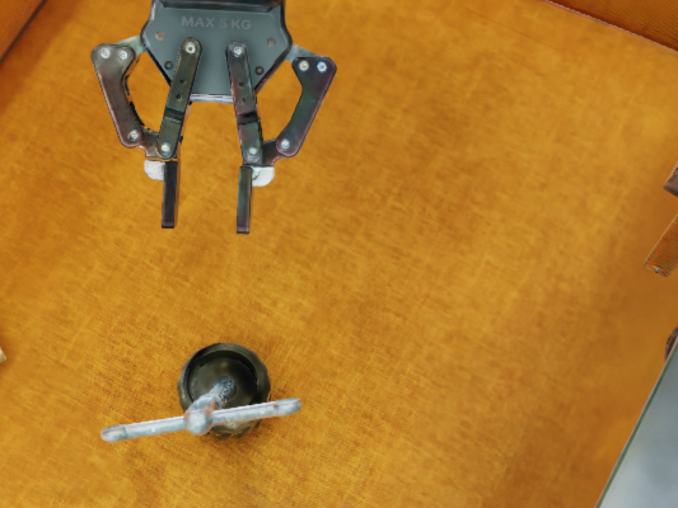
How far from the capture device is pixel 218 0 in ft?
2.96

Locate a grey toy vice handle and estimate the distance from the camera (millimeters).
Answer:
[209,407], 941 millimeters

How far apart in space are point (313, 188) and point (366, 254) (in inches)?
2.36

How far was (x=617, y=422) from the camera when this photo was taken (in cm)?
109.5

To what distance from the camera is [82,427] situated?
1.07m

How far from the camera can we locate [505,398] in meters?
1.08

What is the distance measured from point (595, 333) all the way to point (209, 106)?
0.30 metres

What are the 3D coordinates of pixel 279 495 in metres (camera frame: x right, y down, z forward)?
(-0.037, 0.152, 1.053)

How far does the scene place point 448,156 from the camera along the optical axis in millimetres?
1142

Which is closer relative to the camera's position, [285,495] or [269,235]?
[285,495]

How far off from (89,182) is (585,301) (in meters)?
0.34

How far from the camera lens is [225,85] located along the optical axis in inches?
36.55

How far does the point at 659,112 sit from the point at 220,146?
0.996ft

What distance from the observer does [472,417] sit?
1.07 metres

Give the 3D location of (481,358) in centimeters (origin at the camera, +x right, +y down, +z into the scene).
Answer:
(9.2, 6.8, 109.0)

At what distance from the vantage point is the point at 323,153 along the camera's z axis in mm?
1144

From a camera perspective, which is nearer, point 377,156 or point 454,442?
point 454,442
